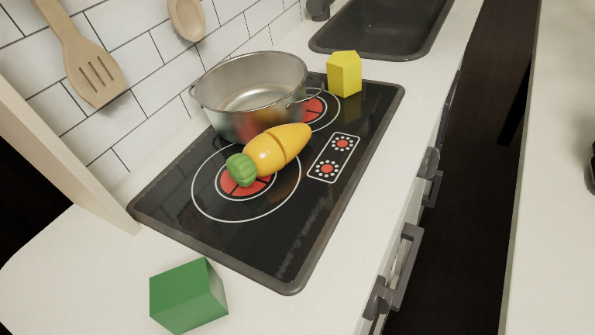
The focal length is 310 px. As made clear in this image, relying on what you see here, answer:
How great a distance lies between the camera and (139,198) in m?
0.302

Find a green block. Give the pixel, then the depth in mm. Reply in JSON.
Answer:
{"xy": [179, 297], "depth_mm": 190}

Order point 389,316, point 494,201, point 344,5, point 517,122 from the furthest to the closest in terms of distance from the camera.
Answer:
point 517,122, point 494,201, point 389,316, point 344,5

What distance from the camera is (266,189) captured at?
287 millimetres

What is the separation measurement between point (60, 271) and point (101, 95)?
15.1 cm

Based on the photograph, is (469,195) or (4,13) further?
(469,195)

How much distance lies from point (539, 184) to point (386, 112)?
22.6 cm

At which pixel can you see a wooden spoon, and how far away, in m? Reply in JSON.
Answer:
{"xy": [192, 27], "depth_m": 0.331}

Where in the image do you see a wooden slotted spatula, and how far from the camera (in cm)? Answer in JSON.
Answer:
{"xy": [91, 84], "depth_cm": 25.9}

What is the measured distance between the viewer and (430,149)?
36.1cm

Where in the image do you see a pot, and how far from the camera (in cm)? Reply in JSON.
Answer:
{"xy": [270, 81], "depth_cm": 39.1}

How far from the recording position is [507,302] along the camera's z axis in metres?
0.304

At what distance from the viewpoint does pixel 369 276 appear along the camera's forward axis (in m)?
0.220

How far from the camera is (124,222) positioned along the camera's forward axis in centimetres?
26.2

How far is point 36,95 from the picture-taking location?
0.248m

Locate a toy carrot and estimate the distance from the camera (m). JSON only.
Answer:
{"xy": [294, 138], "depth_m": 0.287}

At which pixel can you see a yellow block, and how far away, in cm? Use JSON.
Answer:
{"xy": [337, 63], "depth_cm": 34.7}

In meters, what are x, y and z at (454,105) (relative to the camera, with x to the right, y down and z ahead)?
(0.599, -0.235, 1.193)

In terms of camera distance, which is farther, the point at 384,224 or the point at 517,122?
the point at 517,122

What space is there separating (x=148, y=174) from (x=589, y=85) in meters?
0.666

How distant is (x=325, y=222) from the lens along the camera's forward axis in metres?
0.253

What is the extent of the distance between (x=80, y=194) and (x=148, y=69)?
0.468 feet

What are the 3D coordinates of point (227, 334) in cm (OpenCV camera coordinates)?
(-4.6, 11.0, 20.7)
